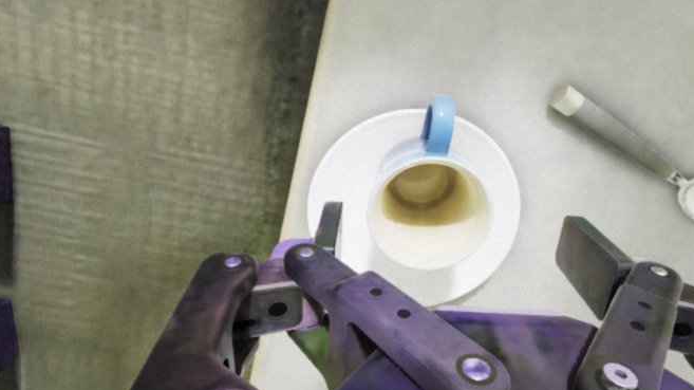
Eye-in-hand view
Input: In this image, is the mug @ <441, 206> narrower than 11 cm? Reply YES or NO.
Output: YES
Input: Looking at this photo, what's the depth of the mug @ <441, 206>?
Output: 256 mm.
